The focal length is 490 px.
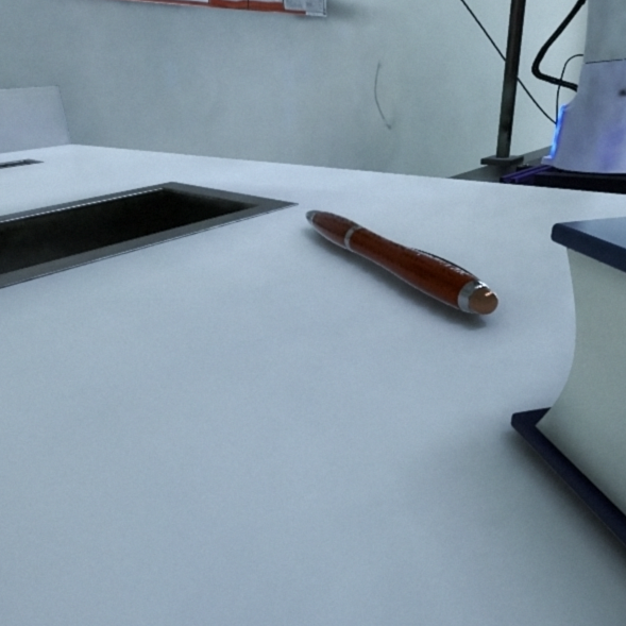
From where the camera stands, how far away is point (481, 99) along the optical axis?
1904 millimetres

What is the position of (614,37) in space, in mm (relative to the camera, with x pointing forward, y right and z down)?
(635, 381, -350)

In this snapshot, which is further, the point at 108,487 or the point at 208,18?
the point at 208,18

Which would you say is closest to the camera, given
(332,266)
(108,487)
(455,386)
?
(108,487)

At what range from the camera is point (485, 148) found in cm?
202.4

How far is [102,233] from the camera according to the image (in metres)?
0.37

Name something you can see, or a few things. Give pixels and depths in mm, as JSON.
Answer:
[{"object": "red pen", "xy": [396, 257], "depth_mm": 183}]

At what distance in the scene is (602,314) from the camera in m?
0.09

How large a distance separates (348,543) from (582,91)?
0.79 meters

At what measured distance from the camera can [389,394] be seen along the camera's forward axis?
124 mm

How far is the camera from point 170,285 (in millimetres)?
198

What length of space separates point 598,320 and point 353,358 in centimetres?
6.7

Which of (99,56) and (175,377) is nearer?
(175,377)

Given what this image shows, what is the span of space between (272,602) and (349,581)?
12mm

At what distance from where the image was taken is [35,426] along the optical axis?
116mm

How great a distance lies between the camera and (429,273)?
0.17 m

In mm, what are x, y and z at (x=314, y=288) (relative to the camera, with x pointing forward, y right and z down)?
(188, 0, -10)

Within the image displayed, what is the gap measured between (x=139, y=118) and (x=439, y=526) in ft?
3.48
